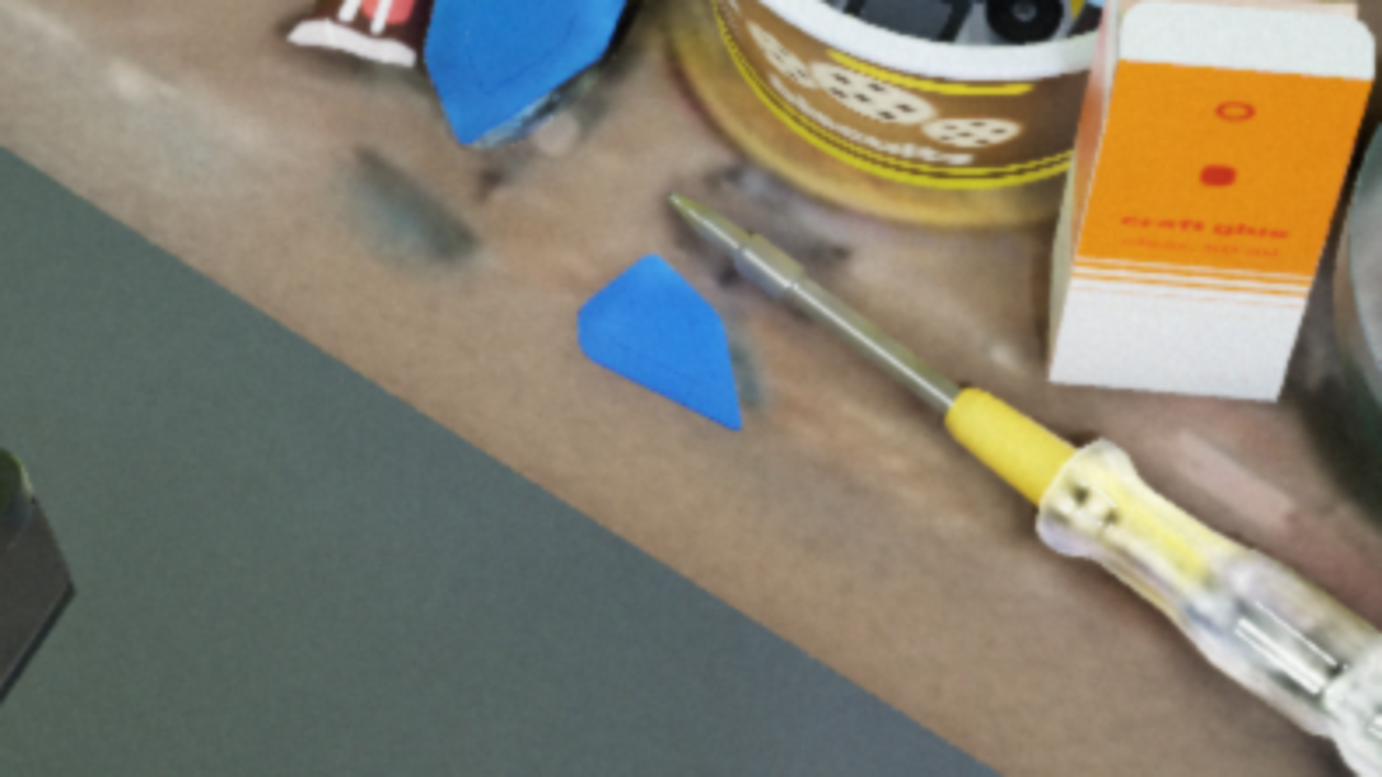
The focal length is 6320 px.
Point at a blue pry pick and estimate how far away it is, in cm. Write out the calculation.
Position in the image: (477, 43)
Endpoints: (423, 52), (604, 52)
Apparent size = 604 − 423 = 181 px
Actual size ≈ 3.1 cm
Depth = focal length × actual size ÷ apparent size = 6320 × 3.1 ÷ 181 = 108.2 cm
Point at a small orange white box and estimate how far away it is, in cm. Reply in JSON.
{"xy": [1180, 176], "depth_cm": 100.3}
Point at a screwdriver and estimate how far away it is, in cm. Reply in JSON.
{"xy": [1166, 568], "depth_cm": 104.9}
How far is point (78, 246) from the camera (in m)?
1.094
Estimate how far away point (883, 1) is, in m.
1.093
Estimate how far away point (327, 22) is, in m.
1.109
